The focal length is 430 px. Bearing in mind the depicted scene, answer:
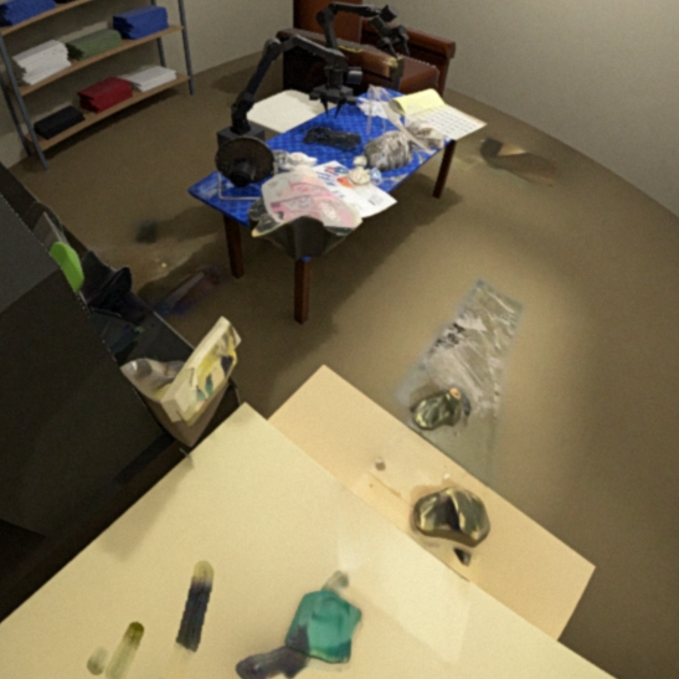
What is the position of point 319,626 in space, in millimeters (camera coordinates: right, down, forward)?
(-29, 745, 936)

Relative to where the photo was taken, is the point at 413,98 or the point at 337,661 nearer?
the point at 337,661

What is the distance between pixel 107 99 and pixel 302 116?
1526mm

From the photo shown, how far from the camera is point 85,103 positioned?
2.17m

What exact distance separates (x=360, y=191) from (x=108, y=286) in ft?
2.87

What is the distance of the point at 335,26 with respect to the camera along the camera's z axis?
2095mm

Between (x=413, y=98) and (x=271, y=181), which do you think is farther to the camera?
(x=413, y=98)

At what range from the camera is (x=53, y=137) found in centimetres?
200.3

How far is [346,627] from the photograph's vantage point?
947 millimetres

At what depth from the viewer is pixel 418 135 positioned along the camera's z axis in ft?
5.04

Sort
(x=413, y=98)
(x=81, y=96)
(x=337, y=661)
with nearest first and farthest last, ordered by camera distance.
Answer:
(x=337, y=661) → (x=413, y=98) → (x=81, y=96)

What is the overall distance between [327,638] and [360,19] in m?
3.13

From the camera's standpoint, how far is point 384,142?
1.41 meters

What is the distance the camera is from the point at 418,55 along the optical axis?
7.453 feet

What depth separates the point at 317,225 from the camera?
1061mm

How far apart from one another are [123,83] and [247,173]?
191.9cm

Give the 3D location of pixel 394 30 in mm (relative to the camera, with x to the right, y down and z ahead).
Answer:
(264, -1252, 1417)
